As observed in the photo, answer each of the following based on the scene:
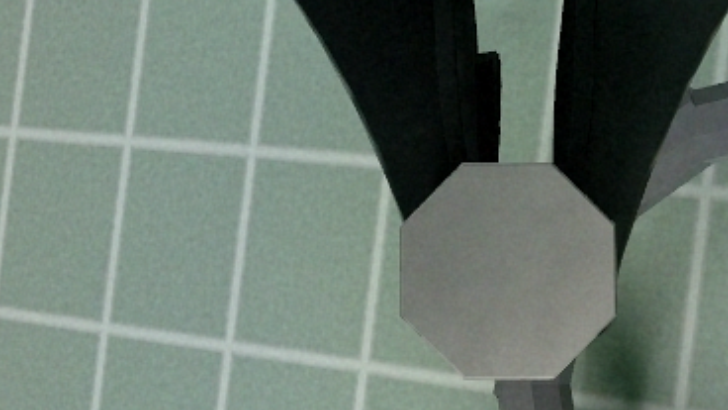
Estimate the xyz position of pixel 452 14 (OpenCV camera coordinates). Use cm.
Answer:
(0.8, -1.6, 13.8)

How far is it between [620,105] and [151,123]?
11.32 inches

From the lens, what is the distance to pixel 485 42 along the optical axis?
1.225ft

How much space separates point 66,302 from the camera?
43.1 cm

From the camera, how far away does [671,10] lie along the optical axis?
0.136 m

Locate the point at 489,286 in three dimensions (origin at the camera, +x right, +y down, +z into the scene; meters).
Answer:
(0.010, 0.006, 0.126)

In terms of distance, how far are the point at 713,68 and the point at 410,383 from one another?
0.100 metres

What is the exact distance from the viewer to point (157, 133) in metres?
0.421

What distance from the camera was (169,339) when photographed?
0.412m

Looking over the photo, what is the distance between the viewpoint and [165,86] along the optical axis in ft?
1.380

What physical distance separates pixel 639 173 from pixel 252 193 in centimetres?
25.8

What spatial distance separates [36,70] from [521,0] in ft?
0.473

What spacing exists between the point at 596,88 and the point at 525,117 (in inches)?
8.78

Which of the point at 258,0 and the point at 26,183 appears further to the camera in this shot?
the point at 26,183

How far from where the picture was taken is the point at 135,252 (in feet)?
1.380

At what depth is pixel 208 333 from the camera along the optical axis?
40.6 centimetres

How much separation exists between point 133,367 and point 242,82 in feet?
0.255

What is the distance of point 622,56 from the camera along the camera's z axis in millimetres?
141

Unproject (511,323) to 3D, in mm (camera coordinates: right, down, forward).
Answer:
(11, 9, 126)
